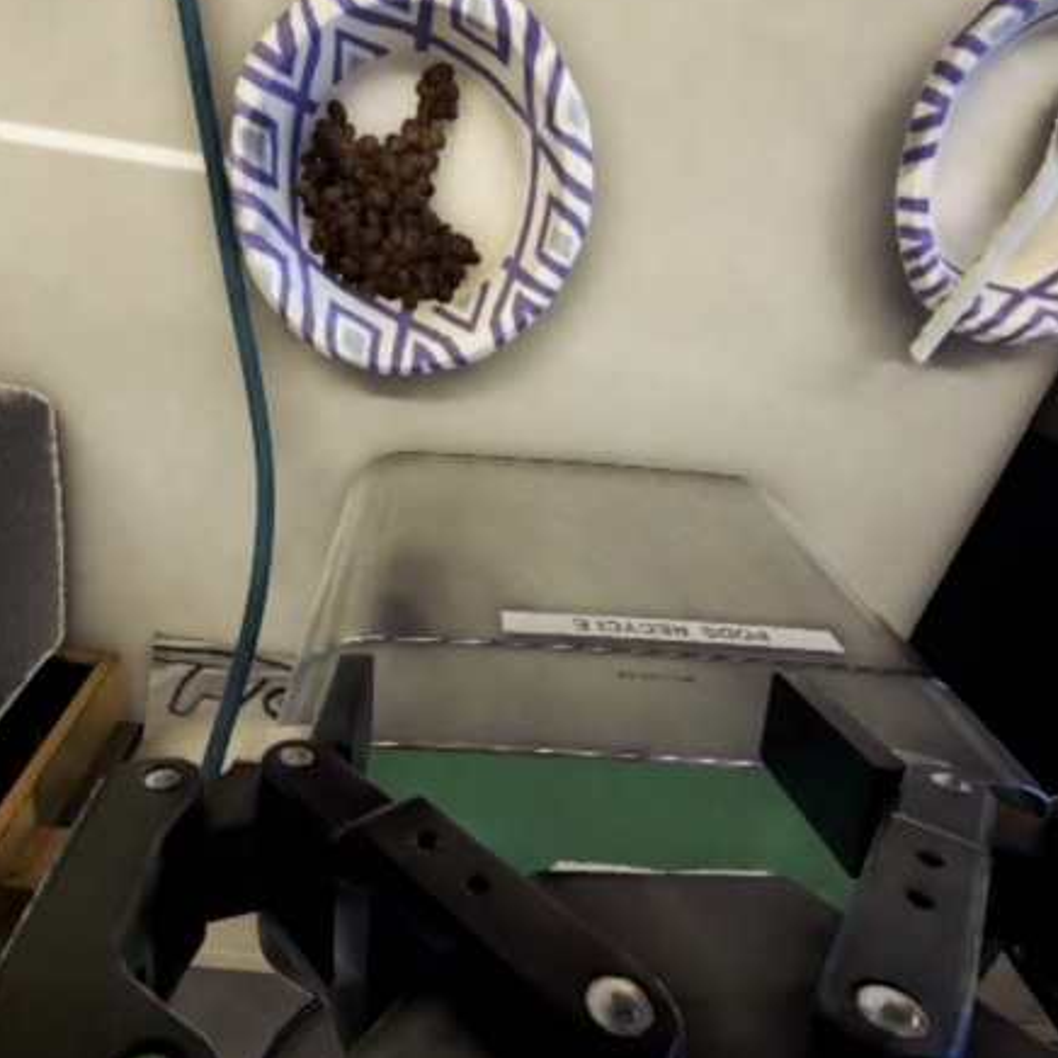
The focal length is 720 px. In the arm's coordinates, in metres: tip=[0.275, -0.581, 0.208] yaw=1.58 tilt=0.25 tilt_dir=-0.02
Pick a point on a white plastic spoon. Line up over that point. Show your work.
White plastic spoon: at (1027, 209)
Where the gripper would land: (501, 391)
Gap right in the image ≈ 0.212 m
Gap up in the image ≈ 0.103 m
Image right, in the arm's axes = (cos(yaw), sin(yaw)) = (cos(1.58), sin(1.58)) = (-0.009, 1.000)
Image up, in the arm's axes = (-sin(yaw), cos(yaw)) = (-1.000, -0.009)
Move = gap right × image right + gap up × image up = 0.212 × (-0.009, 1.000) + 0.103 × (-1.000, -0.009) = (-0.105, 0.211) m
New position = tip + move = (0.275, -0.581) + (-0.105, 0.211) = (0.170, -0.370) m
Distance to move = √((-0.105)² + 0.211²) = 0.236 m
Lined up before moving (within 0.02 m)? 0.236 ≥ 0.02, so no
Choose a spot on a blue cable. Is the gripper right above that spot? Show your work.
Blue cable: at (258, 418)
Where the gripper would land: (501, 391)
Gap right in the image ≈ -0.113 m
Gap up in the image ≈ -0.003 m
Image right, in the arm's axes = (cos(yaw), sin(yaw)) = (cos(1.58), sin(1.58)) = (-0.009, 1.000)
Image up, in the arm's axes = (-sin(yaw), cos(yaw)) = (-1.000, -0.009)
Move = gap right × image right + gap up × image up = -0.113 × (-0.009, 1.000) + (-0.003) × (-1.000, -0.009) = (0.004, -0.113) m
New position = tip + move = (0.275, -0.581) + (0.004, -0.113) = (0.279, -0.694) m
Distance to move = √(0.004² + (-0.113)²) = 0.113 m
Lined up (within 0.02 m)? 0.113 ≥ 0.02, so no
